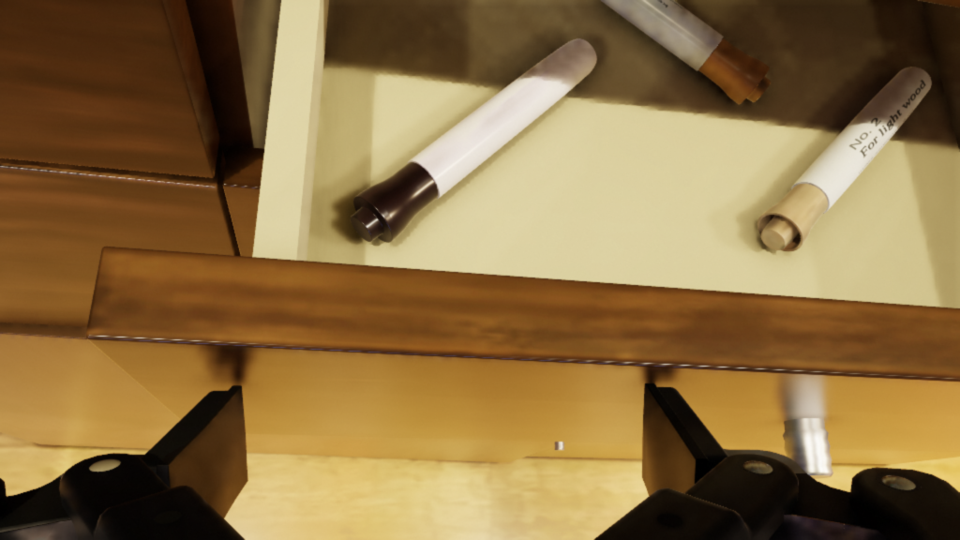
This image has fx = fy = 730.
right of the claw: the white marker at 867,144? yes
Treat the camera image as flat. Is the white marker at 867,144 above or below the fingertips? above
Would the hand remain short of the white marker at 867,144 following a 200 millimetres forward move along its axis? no
